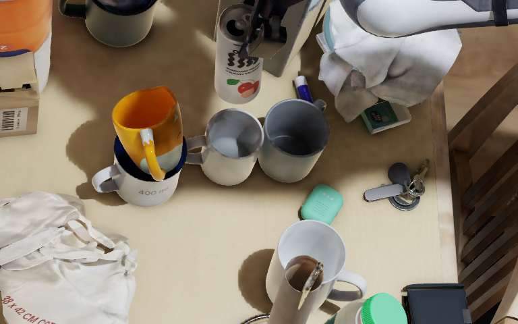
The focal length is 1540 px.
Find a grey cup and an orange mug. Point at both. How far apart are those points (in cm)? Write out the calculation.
Grey cup: at (289, 160), depth ≈ 204.1 cm
Orange mug: at (144, 129), depth ≈ 192.0 cm
Offset across the image ≈ 18.7 cm
Depth offset = 204.1 − 192.0 = 12.1 cm
Total distance = √(offset across the image² + depth offset²) = √(18.7² + 12.1²) = 22.3 cm
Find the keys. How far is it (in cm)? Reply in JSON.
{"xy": [402, 181], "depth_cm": 212.1}
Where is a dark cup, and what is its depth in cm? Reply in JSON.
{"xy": [134, 28], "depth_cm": 212.3}
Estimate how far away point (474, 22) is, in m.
1.534
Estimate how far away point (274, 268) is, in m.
1.951
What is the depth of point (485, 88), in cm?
315.5
